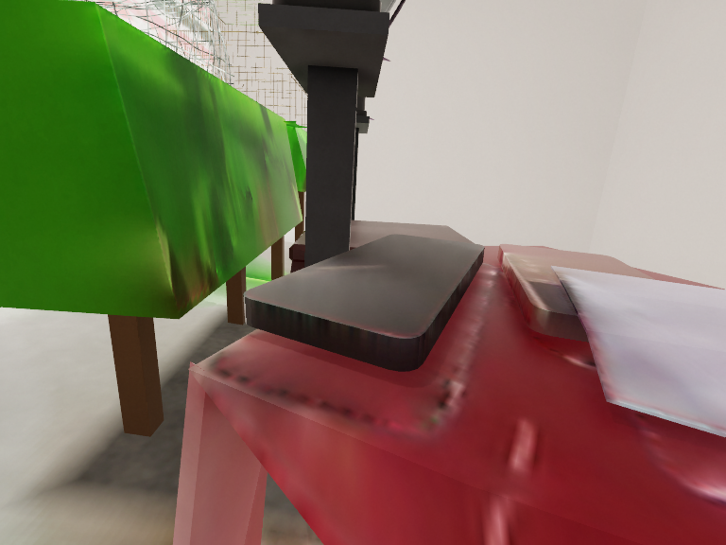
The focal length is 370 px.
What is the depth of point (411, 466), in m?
0.07
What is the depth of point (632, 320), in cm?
11.8
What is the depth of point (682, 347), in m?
0.10
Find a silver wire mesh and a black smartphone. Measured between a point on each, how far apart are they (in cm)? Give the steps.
Silver wire mesh: at (133, 7), depth ≈ 63.8 cm
Black smartphone: at (376, 315), depth ≈ 11.1 cm
Offset across the image ≈ 62.5 cm
Depth offset = 63.8 - 11.1 = 52.7 cm
Distance = √(offset across the image² + depth offset²) = √(62.5² + 52.7²) = 81.8 cm
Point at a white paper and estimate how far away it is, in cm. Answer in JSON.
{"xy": [646, 343], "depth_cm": 10.3}
